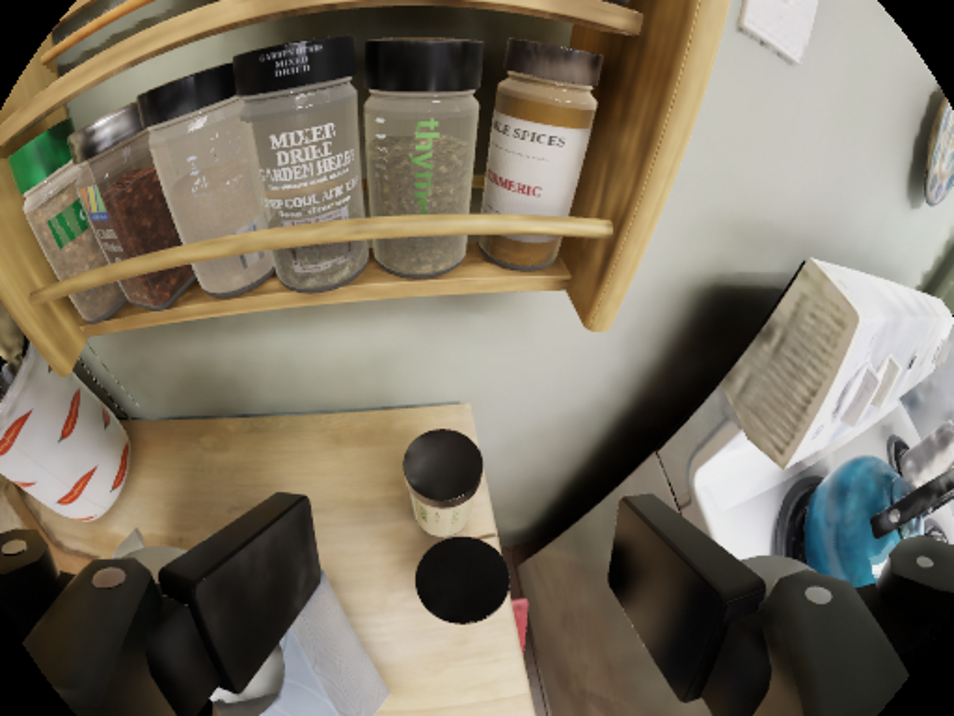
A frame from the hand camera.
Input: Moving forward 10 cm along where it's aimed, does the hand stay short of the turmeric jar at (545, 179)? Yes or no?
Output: no
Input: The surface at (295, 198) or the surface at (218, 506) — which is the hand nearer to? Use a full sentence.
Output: In the comparison of the surface at (295, 198) and the surface at (218, 506), the gripper's nearest is the surface at (295, 198).
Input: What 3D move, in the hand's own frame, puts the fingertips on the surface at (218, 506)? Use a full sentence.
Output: The TCP reaches the surface at (218, 506) after a tool-frame translation of 23.6 cm left, 10.0 cm down and 19.4 cm forward.
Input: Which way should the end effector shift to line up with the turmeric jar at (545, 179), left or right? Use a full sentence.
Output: The lateral correction needed for the turmeric jar at (545, 179) is to the right.
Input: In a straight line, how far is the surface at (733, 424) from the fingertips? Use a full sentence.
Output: The surface at (733, 424) is located 30.2 cm from the end effector's fingertips.
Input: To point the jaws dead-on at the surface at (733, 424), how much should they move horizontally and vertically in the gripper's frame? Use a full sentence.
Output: The alignment correction needed for the surface at (733, 424) in the tool frame is 22.7 cm right and 2.1 cm down.
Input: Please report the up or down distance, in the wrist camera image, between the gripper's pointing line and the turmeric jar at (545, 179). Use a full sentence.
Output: The vertical component of the turmeric jar at (545, 179)'s offset from the gripper axis, in the wrist image, is 11.0 cm up.
